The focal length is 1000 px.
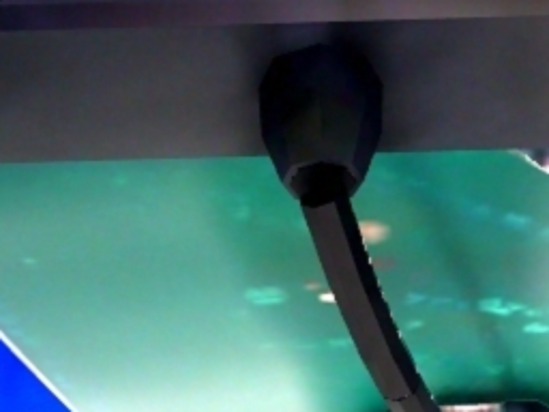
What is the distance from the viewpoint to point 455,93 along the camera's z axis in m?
0.083

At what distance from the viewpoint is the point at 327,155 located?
2.92 inches

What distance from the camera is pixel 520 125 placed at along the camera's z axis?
86mm

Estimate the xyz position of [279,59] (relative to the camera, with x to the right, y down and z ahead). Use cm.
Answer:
(0.0, -1.2, 7.9)

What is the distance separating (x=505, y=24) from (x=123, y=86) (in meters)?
0.031

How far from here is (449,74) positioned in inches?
3.17

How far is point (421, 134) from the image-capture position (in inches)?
3.43

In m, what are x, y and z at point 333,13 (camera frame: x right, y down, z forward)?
(0.004, -0.015, 0.076)

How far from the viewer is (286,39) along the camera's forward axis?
78 mm

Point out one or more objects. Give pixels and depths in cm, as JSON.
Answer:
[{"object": "black cable", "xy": [359, 299], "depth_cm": 7.7}]

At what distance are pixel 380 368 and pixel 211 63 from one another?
0.028m

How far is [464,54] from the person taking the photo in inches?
3.10

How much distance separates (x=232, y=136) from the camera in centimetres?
8.8

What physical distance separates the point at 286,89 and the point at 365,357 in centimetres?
2.2
